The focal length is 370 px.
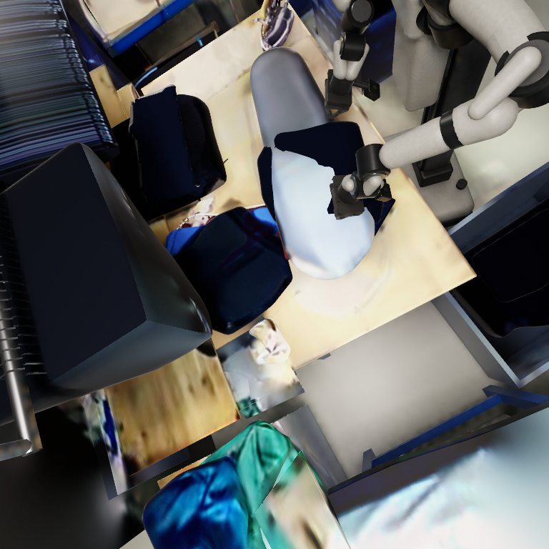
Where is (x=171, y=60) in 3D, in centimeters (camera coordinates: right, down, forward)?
(-50.7, -105.1, 181.0)

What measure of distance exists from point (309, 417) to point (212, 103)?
1335 millimetres

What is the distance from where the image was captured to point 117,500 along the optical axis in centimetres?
110.2

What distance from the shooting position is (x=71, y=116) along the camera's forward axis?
0.78 meters

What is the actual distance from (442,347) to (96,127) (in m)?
1.56

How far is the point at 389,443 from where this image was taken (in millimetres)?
1619

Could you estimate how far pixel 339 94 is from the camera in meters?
0.96

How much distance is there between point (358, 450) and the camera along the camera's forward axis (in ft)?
5.39

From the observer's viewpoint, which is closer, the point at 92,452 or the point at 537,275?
the point at 92,452

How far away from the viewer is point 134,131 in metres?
1.34

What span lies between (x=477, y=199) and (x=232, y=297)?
1.33 m

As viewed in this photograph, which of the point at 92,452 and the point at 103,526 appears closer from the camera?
the point at 103,526

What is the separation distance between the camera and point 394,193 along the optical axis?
44.23 inches

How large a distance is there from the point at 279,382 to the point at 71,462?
0.62 m

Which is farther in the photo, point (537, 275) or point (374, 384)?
point (374, 384)

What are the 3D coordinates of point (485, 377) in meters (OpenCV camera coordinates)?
(0.905, 0.441, 1.586)

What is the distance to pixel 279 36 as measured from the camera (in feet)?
4.33
